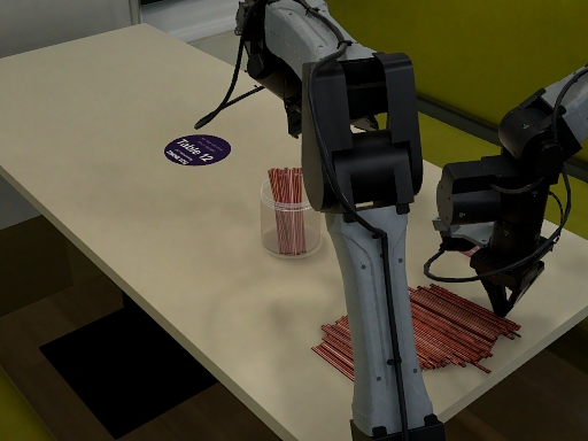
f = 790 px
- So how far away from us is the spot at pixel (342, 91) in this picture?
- ~64.4 cm
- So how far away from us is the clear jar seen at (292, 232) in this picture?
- ~114.4 cm
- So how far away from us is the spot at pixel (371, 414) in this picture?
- ~67.2 cm
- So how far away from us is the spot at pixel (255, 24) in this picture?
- ~83.1 cm
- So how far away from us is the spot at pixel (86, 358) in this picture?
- ~203.0 cm
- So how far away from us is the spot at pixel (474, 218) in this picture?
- ~91.0 cm
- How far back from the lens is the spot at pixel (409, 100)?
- ~66.0 cm
